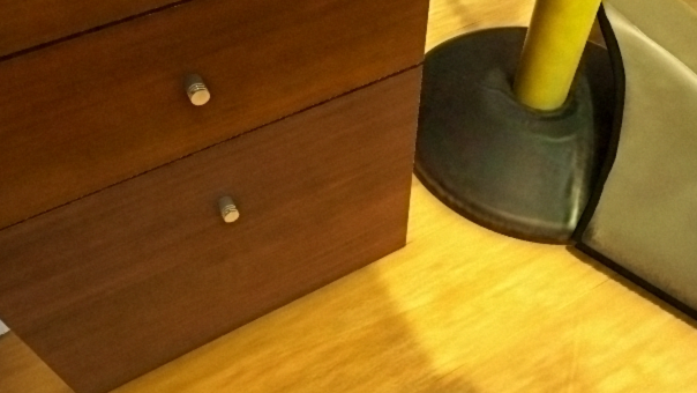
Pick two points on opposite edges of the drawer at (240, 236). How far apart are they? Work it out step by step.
Real span ≈ 34.8 cm
Opposite edges: (10, 328), (412, 169)
Span in the image = sqrt((412 - 10)^2 + (328 - 169)^2) = 432 px
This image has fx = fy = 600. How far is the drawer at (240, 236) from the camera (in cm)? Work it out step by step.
Depth = focal length * real span / span in the image = 600 * 34.8 / 432 = 48.3 cm
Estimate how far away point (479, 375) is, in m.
0.56
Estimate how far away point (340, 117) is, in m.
0.46
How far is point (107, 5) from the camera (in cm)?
30.7
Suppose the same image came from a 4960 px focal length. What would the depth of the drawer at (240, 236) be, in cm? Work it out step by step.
Depth = focal length * real span / span in the image = 4960 * 34.8 / 432 = 399.6 cm
